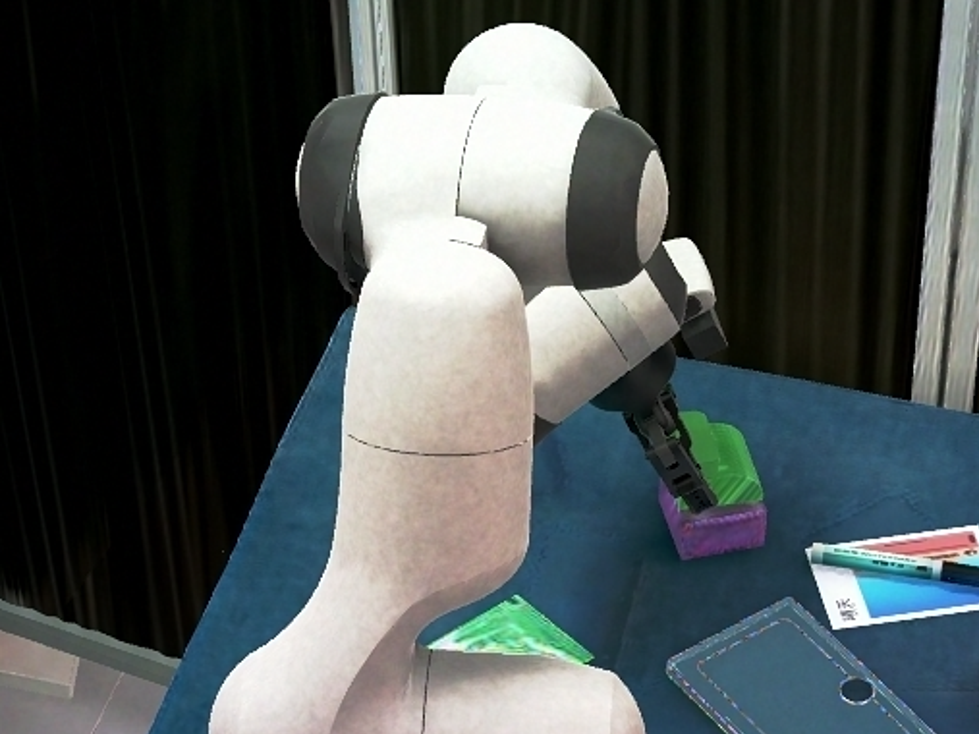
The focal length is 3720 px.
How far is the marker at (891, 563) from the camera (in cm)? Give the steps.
True span ~ 9.9 cm
Endpoints: (811, 552), (941, 571)
Span in the image = sqrt((941 - 811)**2 + (571 - 552)**2) = 131 px
Distance = focal length * true span / span in the image = 3720 * 9.9 / 131 = 281.1 cm
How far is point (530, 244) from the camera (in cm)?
213.4
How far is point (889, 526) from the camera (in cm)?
285.2
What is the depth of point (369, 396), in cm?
209.6
